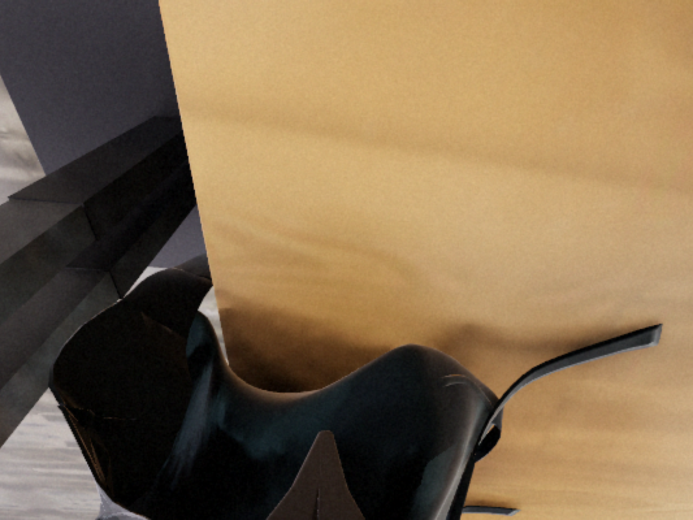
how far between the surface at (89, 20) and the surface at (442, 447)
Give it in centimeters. About 78.8 cm apart.
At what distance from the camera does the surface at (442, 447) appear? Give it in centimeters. The camera is 14.9 cm from the surface at (442, 447).
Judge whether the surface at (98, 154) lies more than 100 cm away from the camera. No
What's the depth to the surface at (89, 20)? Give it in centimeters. 56.7 cm or so.
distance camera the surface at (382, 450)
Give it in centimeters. Approximately 13.6 cm.
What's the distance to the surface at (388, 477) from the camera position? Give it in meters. 0.131 m, roughly.
